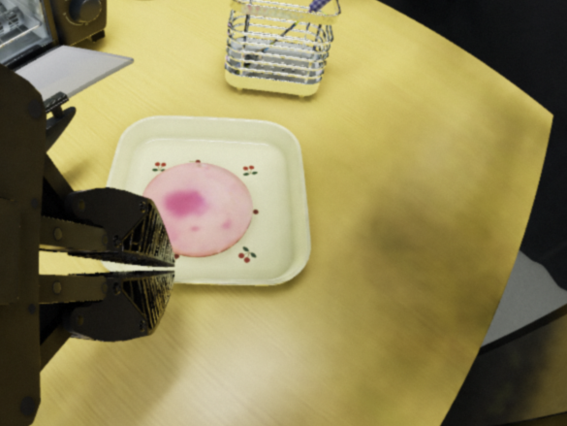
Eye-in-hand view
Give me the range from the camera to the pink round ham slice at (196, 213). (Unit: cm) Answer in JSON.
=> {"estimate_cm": 28.6}
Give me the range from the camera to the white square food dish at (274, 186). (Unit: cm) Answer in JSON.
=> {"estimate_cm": 31.6}
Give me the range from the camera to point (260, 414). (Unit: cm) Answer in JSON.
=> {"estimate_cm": 22.0}
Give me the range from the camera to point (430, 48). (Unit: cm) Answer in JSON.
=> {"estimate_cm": 51.4}
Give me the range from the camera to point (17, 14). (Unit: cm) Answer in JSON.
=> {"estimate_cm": 34.5}
